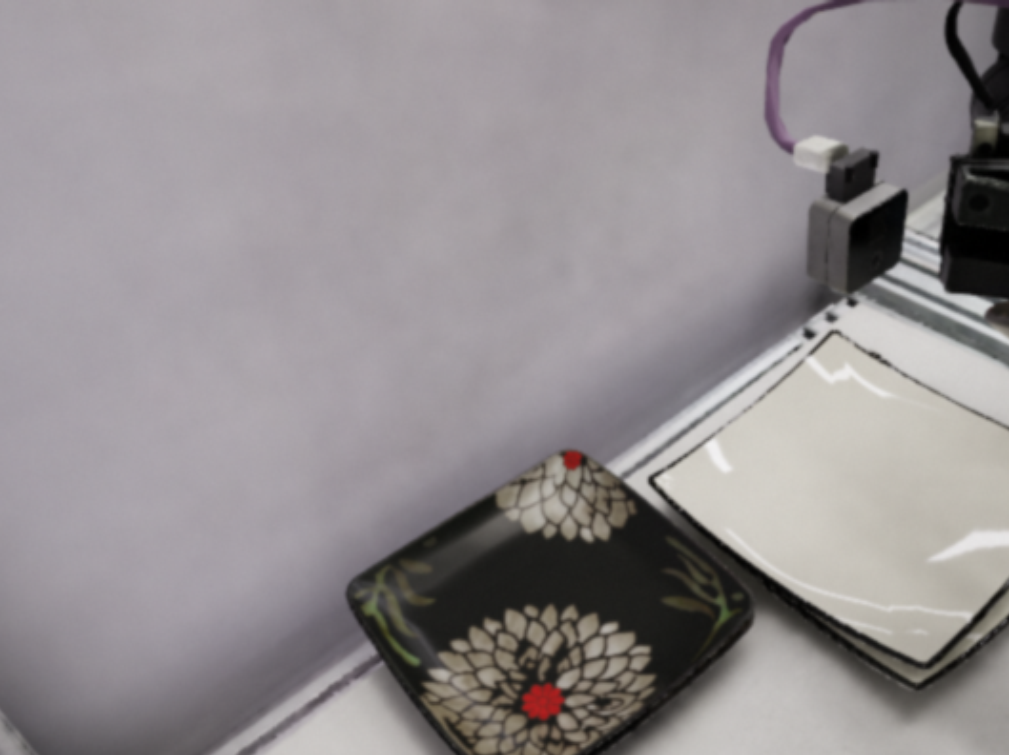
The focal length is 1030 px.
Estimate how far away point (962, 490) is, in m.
0.691
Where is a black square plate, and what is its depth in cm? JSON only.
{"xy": [491, 654], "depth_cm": 62.6}
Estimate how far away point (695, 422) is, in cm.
82.2
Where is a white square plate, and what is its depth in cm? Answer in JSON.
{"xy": [874, 494], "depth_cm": 69.6}
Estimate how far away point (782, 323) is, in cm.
95.2
